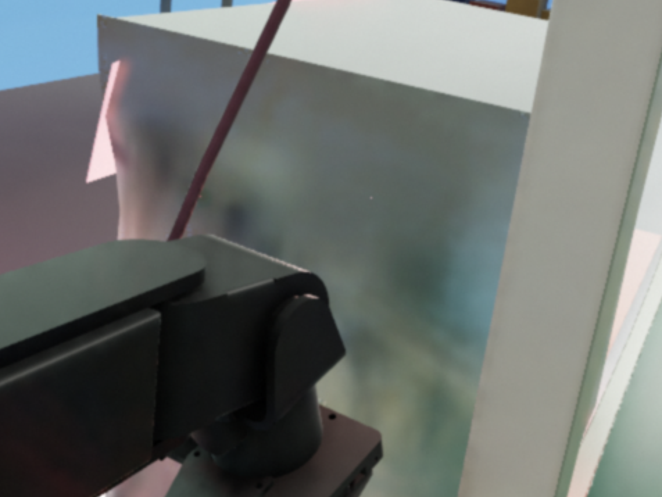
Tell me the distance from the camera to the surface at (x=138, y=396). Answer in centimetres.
35.6 cm.

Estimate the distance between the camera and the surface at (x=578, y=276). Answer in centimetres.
37.9 cm.

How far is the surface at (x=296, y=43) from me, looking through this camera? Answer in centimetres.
59.7 cm.

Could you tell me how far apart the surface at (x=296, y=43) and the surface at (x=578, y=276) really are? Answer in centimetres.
27.9 cm.

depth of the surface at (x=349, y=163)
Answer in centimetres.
55.0 cm.

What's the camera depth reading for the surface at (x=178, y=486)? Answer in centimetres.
47.0 cm.

